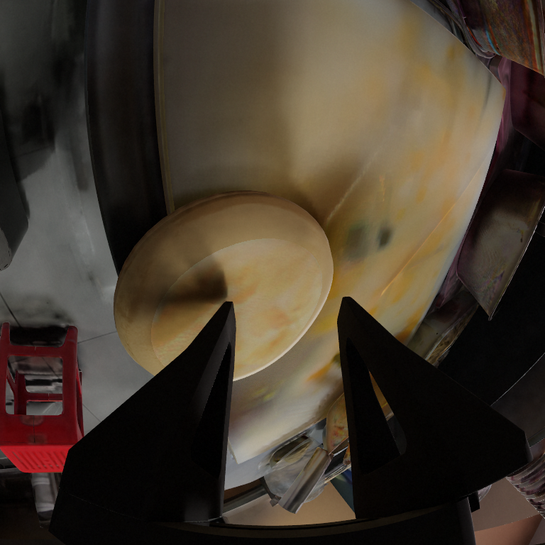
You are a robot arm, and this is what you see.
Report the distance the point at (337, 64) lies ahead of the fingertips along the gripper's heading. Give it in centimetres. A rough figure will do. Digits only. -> 6
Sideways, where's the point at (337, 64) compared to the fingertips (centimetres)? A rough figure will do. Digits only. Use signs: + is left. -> -2
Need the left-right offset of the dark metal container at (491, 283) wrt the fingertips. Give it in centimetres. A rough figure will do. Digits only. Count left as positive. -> -32
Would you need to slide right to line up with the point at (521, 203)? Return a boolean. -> True
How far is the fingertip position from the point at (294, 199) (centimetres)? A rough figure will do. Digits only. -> 6
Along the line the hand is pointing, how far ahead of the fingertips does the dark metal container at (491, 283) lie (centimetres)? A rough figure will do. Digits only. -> 16
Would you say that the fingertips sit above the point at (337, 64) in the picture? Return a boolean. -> False
